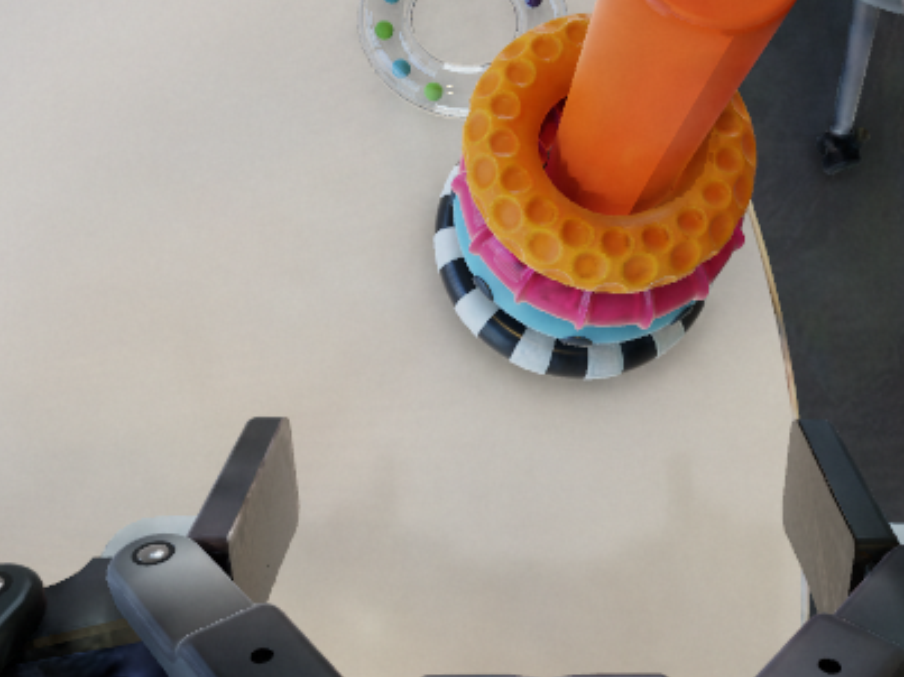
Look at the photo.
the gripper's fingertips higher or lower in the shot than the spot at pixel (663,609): Higher.
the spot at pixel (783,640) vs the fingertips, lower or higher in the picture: Lower.
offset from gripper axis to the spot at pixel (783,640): 8.7 centimetres right, 15.4 centimetres down.
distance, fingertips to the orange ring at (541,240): 10.5 centimetres.
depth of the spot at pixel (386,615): 34.8 centimetres.
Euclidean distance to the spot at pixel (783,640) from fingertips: 21.5 centimetres.
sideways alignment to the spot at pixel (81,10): 17.9 centimetres left.
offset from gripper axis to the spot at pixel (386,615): 5.3 centimetres left, 13.6 centimetres down.
